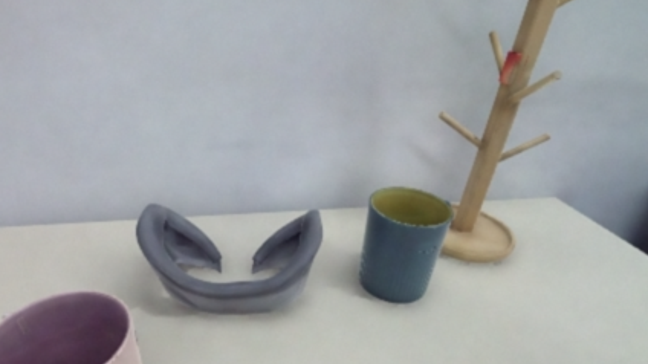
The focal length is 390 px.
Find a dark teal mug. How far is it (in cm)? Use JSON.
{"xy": [413, 240], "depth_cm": 35.5}
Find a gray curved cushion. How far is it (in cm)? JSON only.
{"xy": [155, 228], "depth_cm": 35.3}
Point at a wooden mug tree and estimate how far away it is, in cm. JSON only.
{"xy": [492, 240], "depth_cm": 49.5}
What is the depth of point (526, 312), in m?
0.400
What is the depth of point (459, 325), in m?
0.380
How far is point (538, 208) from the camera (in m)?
0.598
